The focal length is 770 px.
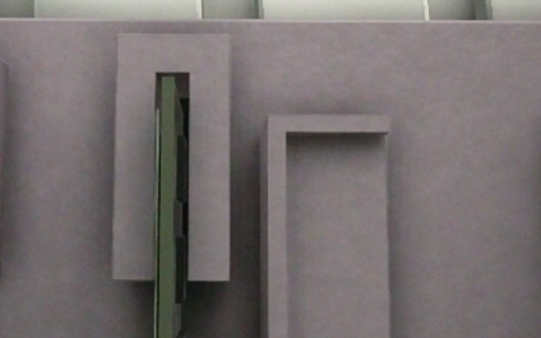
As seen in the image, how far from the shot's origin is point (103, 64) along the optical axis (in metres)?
0.128

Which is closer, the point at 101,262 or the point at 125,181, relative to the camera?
the point at 125,181

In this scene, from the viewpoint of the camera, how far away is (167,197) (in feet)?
0.315

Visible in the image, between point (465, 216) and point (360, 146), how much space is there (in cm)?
2.6

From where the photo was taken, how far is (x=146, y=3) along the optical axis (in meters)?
0.135

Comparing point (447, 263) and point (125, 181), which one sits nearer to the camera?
point (125, 181)

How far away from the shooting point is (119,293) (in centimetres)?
12.6

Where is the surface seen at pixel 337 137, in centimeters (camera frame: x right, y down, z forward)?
(1.0, -0.5, 11.6)

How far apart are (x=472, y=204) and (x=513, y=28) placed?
0.031 m

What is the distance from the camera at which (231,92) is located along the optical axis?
0.130 m

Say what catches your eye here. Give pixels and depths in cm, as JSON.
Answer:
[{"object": "memory module", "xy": [170, 268], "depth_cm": 9.6}]

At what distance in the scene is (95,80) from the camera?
0.128m

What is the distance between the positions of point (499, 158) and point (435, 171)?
0.035ft

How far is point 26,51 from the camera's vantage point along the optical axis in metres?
0.128

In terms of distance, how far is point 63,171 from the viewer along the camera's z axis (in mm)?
126

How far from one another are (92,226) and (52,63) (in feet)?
0.093

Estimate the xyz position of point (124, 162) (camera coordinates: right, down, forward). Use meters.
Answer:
(-0.020, -0.001, 0.106)

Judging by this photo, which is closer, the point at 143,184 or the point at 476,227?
the point at 143,184
